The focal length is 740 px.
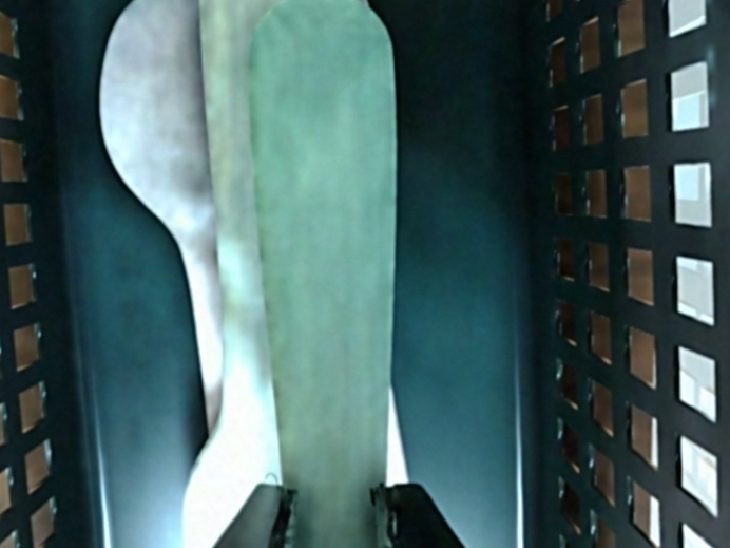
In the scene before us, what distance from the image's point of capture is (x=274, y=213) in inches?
4.04

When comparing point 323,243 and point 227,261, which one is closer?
point 323,243

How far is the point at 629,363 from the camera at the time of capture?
119mm

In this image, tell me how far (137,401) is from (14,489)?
3.5 centimetres

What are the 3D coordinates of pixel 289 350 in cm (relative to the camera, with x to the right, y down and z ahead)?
(-1.0, 1.0, 10.0)

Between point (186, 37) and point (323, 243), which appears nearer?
point (323, 243)

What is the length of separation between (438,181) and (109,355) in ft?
0.27

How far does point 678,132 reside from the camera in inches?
3.84

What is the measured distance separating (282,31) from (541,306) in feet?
0.27

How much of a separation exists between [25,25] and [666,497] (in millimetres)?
143

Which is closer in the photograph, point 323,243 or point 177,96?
point 323,243

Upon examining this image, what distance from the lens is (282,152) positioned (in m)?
0.10

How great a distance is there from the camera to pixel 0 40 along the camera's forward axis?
16.0 centimetres

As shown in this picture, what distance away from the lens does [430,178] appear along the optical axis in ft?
0.53

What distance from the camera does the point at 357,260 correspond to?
102 mm

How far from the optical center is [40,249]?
14.8 centimetres

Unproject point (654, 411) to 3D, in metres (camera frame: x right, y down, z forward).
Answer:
(0.042, 0.020, 0.110)

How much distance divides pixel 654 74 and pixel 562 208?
0.07m

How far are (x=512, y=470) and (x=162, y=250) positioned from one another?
9.2 centimetres

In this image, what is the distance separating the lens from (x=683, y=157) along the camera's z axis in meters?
0.10

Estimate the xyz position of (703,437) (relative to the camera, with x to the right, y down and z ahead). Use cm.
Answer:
(4.3, 2.1, 9.8)
